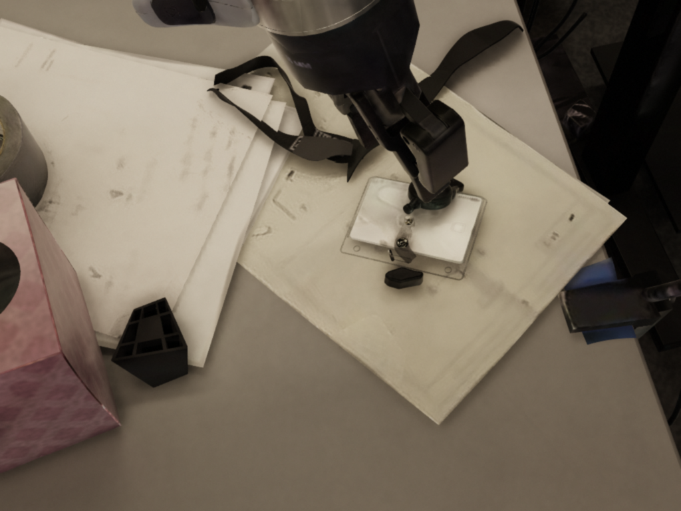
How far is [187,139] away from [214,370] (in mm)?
183

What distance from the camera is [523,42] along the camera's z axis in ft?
2.239

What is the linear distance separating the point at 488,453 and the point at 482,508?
0.112ft

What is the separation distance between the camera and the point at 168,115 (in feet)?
2.139

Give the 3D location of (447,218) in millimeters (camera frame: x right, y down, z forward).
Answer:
(74, -26, 593)

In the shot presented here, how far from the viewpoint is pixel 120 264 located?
595 mm

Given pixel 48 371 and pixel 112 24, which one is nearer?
pixel 48 371

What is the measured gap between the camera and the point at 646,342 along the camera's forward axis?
134.6 centimetres

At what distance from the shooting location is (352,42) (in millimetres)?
405

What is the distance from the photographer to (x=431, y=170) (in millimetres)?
458

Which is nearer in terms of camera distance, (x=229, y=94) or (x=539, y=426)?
(x=539, y=426)

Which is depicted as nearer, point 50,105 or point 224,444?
point 224,444

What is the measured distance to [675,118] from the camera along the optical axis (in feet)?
4.692

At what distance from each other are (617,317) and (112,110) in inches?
15.76

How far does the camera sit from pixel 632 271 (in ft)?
4.369

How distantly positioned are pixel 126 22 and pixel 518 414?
1.459ft

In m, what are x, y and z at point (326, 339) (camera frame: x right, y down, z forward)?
(-0.009, 0.056, 0.571)

